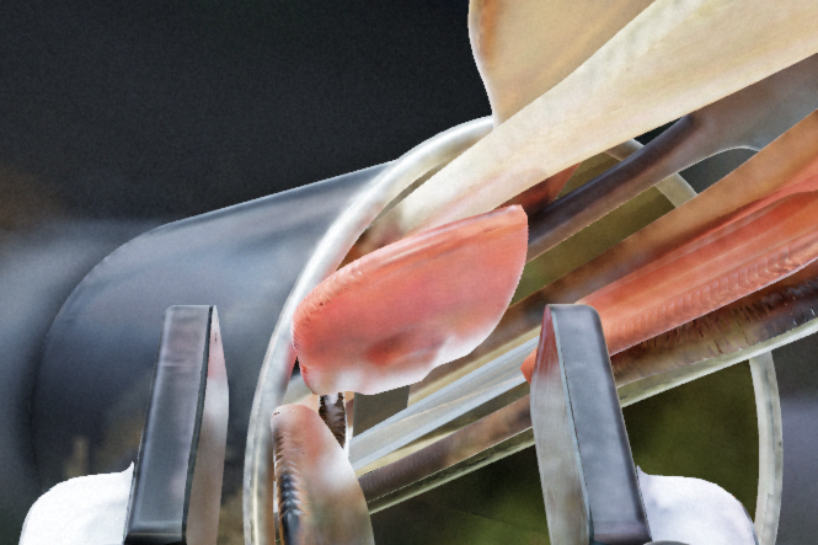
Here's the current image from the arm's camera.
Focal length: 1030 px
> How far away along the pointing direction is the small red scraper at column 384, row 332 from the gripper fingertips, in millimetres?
7 mm
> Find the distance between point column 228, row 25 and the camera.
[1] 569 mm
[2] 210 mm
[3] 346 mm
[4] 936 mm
[3] 346 mm
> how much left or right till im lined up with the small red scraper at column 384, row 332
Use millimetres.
right: 1 mm
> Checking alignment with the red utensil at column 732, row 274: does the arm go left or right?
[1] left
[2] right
[2] right
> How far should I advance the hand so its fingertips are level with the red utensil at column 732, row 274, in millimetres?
12 mm
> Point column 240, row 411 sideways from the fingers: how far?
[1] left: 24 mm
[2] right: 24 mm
[1] left: 24 mm
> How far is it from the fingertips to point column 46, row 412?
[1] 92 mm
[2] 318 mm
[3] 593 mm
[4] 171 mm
[4] 171 mm
